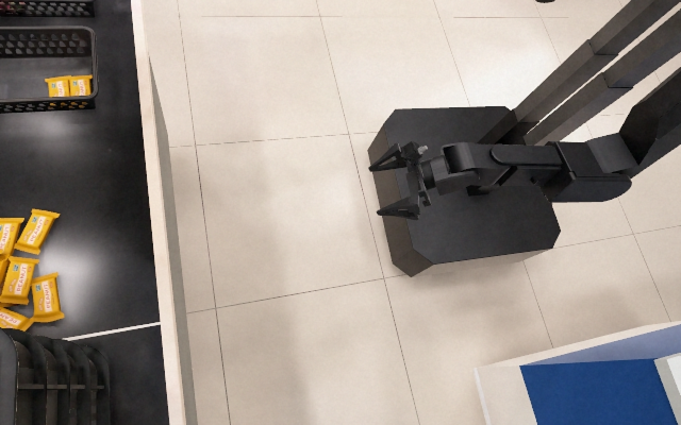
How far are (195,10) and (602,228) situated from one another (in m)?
2.046

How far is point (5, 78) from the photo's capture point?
811 mm

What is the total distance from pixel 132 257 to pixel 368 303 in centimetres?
104.2

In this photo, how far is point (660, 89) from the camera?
77.6cm

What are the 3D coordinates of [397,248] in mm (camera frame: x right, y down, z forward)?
(207, 130, 1635)

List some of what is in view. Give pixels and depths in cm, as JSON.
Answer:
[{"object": "black plastic basket", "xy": [31, 71], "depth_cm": 82.6}, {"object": "yellow snack packet", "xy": [35, 230], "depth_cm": 72.6}]

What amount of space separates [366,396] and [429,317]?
14.76 inches

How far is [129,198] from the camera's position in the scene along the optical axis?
0.791 metres

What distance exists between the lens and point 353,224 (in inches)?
69.04

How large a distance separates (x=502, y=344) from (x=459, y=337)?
182 mm

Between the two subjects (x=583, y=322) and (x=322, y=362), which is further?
(x=583, y=322)

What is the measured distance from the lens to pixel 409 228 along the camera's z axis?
60.19 inches

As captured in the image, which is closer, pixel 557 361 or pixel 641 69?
pixel 641 69

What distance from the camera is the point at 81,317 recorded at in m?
0.709

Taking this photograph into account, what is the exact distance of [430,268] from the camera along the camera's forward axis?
1566 mm

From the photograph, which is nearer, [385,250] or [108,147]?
[108,147]

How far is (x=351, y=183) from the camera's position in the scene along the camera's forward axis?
1.814 m

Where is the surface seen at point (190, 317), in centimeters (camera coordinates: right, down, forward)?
(-50.0, 35.0, 150.0)
